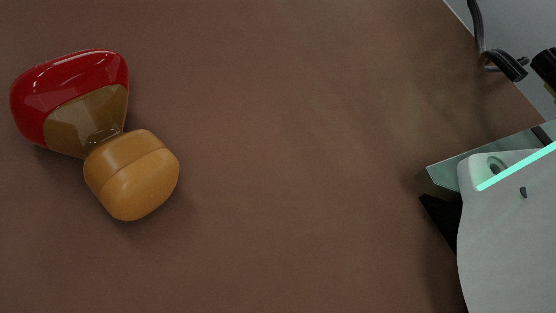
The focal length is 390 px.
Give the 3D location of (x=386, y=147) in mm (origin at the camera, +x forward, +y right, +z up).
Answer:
(273, 76, 6)

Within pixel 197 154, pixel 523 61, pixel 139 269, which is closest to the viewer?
pixel 139 269

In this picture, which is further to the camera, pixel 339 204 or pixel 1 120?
pixel 339 204

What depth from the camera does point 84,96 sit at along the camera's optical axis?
173 mm

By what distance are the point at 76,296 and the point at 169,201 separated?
0.058 m

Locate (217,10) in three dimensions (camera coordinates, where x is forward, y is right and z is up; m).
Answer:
(0.289, -0.045, 0.108)

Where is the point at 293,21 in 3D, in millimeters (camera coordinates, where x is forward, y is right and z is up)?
(313, 12, 108)

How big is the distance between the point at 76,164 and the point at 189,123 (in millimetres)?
64

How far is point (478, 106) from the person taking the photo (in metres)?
0.339

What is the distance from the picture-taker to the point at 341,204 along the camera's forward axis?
235 mm

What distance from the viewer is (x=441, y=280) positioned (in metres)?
0.230

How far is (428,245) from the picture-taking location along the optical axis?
241mm

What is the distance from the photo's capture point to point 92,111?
17.8 centimetres

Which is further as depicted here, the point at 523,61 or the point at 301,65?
the point at 523,61

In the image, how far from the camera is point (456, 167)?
241mm

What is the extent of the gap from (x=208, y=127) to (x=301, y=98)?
0.241ft

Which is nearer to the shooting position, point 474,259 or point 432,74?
point 474,259

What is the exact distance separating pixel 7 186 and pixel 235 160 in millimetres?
110

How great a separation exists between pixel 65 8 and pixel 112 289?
0.176 meters

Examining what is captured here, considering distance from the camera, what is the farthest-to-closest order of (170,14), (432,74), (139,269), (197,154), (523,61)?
(523,61), (432,74), (170,14), (197,154), (139,269)

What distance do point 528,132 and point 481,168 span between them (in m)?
0.089

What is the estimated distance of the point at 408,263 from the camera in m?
0.229

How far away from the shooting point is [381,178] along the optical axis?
257 millimetres
